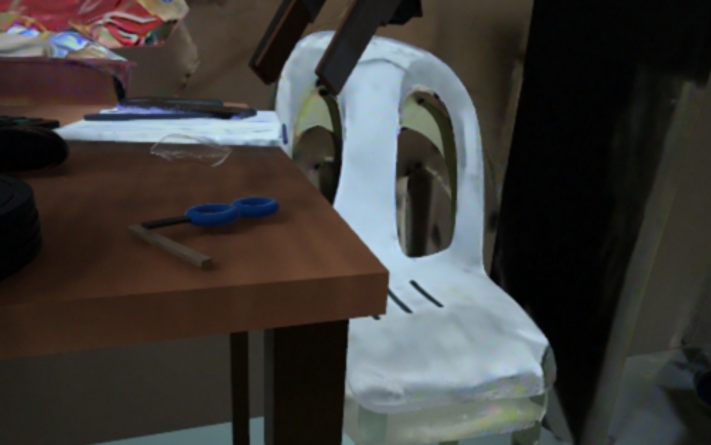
Operator: Camera-wise, the open white notebook seen at [268, 132] or the spot at [430, 368], which is closer?
Robot: The open white notebook seen at [268, 132]
Operator: Depth estimate for the plastic basket seen at [44, 86], please. Use m.
Robot: 0.654 metres
Operator: Work out how far the white plastic chair seen at [469, 314] is from the open white notebook seen at [268, 132]. Use m.
Robot: 0.410 metres
Operator: depth from camera for the black phone seen at [165, 108]
Use m.
Robot: 0.581 metres
Operator: Give me the depth of the white plastic chair seen at [469, 314]. Use m.
Robot: 0.716 metres
Operator: Would the spot at [115, 117] be farther from the viewpoint than the spot at [172, 248]? Reply YES or NO.
Robot: YES
Operator: Give me the range from the camera to the blue scissors seen at [220, 216]. Use m.
Robot: 0.229 metres
Operator: From the plastic basket seen at [44, 86], how far is the black phone seen at [165, 108], in m?
Robot: 0.213 metres
